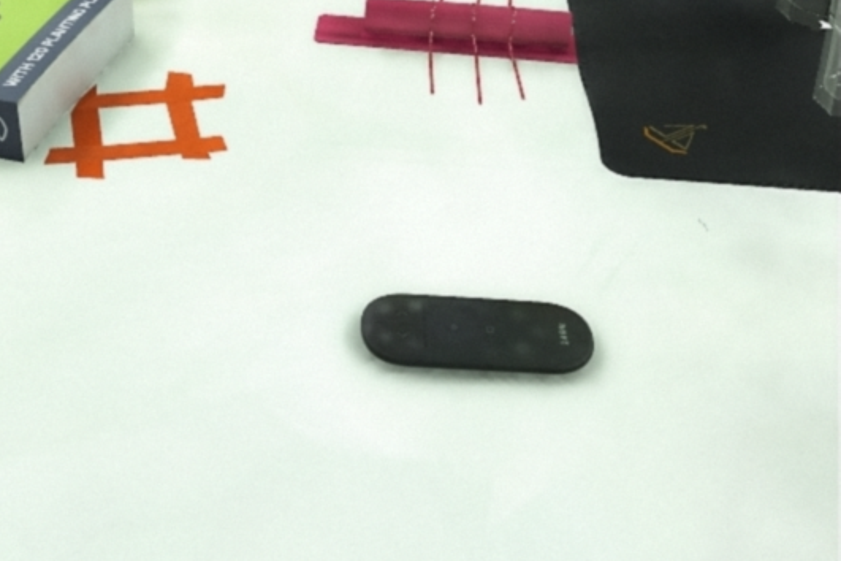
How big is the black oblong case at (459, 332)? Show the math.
True size ≈ 11.9 cm
Edge pixels: (361, 327), (593, 341)
Apparent size = √((593 − 361)² + (341 − 327)²) = 232 px
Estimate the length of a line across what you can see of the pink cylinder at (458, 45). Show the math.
True size ≈ 19.3 cm
Edge pixels: (313, 35), (576, 54)
Apparent size = √((576 − 313)² + (54 − 35)²) = 264 px
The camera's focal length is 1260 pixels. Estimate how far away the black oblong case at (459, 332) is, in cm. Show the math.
Depth = focal length × true size ÷ apparent size = 1260 × 11.9 ÷ 232 = 64.6 cm
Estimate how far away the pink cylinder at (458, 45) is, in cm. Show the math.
Depth = focal length × true size ÷ apparent size = 1260 × 19.3 ÷ 264 = 92.1 cm
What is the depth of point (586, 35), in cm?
94.8
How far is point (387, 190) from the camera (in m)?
0.769
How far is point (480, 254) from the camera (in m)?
0.719
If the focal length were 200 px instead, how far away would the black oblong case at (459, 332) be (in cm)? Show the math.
Depth = focal length × true size ÷ apparent size = 200 × 11.9 ÷ 232 = 10.3 cm
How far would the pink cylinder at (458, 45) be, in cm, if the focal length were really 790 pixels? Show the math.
Depth = focal length × true size ÷ apparent size = 790 × 19.3 ÷ 264 = 57.8 cm
